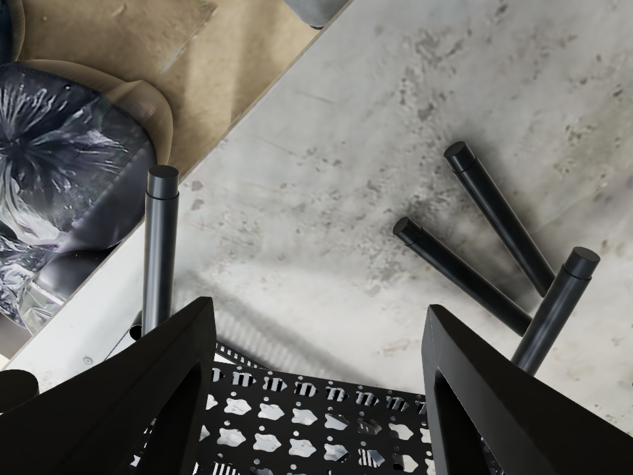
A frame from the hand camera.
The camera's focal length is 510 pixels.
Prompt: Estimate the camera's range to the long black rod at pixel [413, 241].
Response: Depth: 34.3 cm.

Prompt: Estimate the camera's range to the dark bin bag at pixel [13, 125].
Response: Depth: 84.4 cm.

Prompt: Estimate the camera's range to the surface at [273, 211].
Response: Depth: 35.4 cm.

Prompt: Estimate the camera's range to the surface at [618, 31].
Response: Depth: 28.6 cm.

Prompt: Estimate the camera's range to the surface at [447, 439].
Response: Depth: 10.0 cm.

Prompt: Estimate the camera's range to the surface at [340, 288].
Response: Depth: 38.7 cm.

